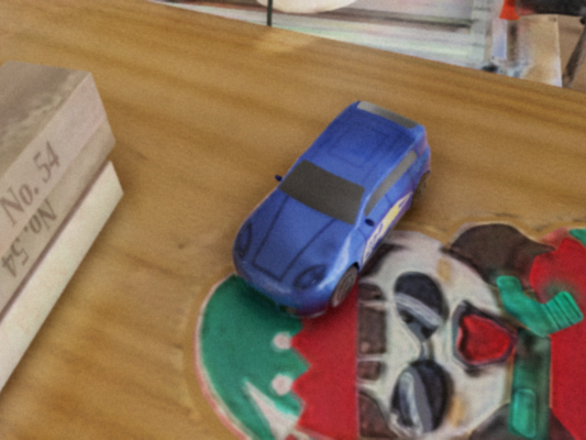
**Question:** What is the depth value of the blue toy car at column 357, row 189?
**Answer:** 14.3 cm.

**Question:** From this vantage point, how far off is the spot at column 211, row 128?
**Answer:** 19.5 cm.

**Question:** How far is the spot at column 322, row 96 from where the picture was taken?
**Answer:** 20.4 cm.

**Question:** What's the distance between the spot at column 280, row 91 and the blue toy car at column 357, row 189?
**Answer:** 7.8 cm.

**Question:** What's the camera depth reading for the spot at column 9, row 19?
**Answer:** 24.7 cm.

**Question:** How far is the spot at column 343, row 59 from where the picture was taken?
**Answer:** 21.8 cm.

